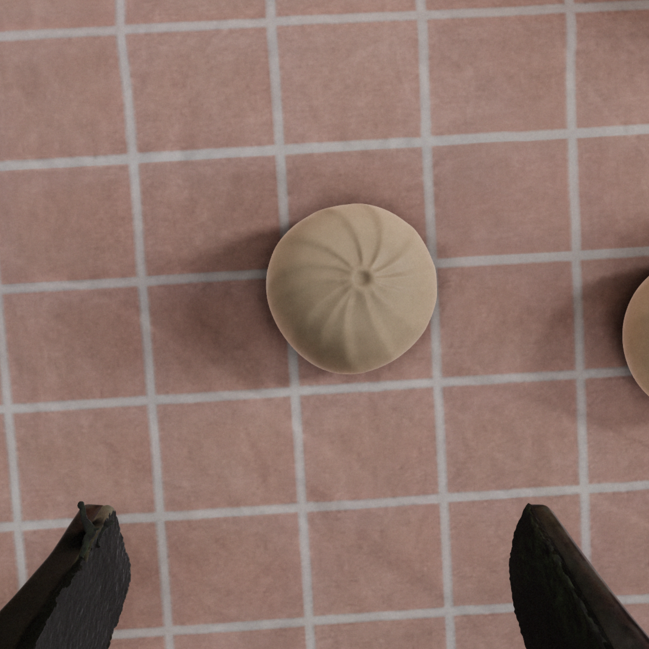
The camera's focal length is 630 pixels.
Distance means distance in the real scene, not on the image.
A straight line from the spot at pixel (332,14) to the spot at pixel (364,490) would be 15 cm long.
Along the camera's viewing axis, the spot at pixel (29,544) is 21 cm out.
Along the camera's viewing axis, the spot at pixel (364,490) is 21 cm out.
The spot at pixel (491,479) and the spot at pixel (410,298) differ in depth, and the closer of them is the spot at pixel (410,298).
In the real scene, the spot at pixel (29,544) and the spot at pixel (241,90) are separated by 16 cm, point to point.
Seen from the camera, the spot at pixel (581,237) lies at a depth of 21 cm.
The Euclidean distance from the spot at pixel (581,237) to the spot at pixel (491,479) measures 9 cm.
